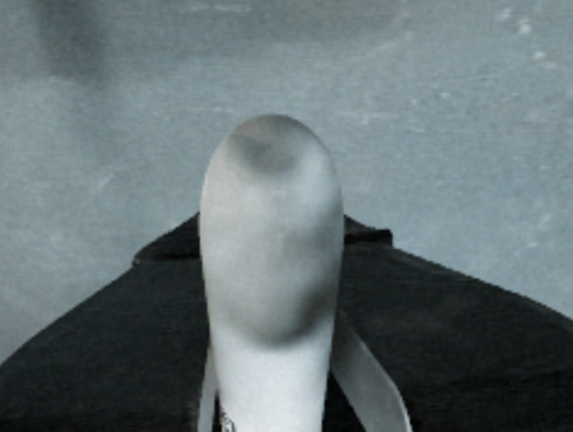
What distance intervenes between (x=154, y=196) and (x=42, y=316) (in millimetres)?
113

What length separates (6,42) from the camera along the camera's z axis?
224 mm

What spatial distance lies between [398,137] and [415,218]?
0.050 metres

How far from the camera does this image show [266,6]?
216 mm

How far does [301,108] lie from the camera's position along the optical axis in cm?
25.3

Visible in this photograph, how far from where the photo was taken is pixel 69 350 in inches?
3.59

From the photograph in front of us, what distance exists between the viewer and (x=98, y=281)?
0.349 meters

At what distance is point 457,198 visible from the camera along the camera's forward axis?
0.300 m

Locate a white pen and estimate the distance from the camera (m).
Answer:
(257, 228), 0.065 m

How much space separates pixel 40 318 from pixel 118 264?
0.064 meters

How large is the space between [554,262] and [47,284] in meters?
0.184

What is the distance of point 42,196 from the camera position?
291mm

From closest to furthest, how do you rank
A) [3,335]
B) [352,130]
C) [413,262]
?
[413,262], [352,130], [3,335]

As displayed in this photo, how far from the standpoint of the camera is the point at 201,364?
8.7 cm

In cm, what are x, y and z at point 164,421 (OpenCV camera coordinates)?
(-1.0, 1.7, 7.6)

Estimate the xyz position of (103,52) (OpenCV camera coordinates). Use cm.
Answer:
(-4.5, -4.0, 22.9)

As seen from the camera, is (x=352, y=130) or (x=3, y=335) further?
(x=3, y=335)
